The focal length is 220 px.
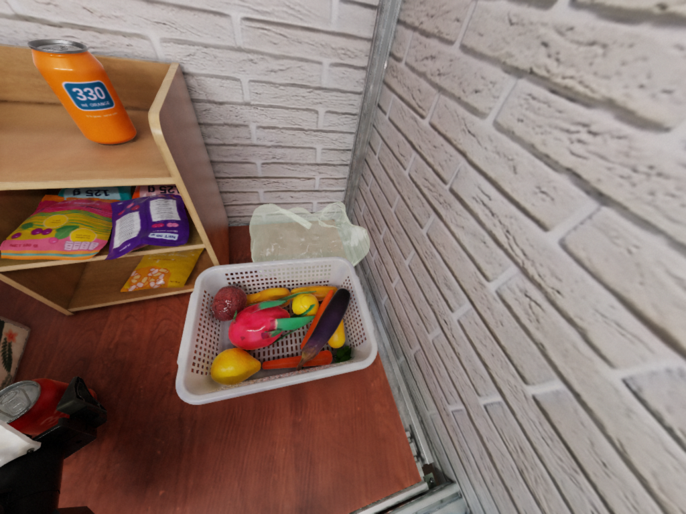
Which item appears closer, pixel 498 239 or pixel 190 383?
pixel 498 239

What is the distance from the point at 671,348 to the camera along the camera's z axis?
15.6 cm

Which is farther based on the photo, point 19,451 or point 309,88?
point 309,88

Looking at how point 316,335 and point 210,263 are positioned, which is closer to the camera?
point 316,335

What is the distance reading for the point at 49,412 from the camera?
32.2 cm

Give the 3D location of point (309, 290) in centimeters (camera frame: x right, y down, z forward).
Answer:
(-8.6, 8.4, 56.2)

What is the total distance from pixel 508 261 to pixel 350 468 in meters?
0.439

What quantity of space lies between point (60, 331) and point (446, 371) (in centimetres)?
77.5

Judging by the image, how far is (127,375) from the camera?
1.424 feet

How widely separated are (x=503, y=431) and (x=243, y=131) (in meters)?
0.752

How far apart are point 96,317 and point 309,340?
0.477 metres

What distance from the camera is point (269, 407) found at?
43.6 centimetres

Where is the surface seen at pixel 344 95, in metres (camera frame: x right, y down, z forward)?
(0.002, -0.390, 0.536)

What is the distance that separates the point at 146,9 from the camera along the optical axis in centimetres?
36.6

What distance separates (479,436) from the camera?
34.0 centimetres

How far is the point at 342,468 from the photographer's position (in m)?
0.398

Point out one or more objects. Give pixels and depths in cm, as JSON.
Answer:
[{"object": "white plastic basket", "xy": [194, 383], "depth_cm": 37.5}, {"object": "purple eggplant", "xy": [339, 306], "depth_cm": 48.6}, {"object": "translucent plastic bag", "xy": [315, 237], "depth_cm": 58.3}, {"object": "purple snack bag", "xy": [149, 226], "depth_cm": 41.4}, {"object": "dark red round fruit", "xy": [234, 295], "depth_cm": 47.6}, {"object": "orange soda can", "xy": [87, 110], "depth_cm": 31.2}]

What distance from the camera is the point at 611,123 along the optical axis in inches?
6.69
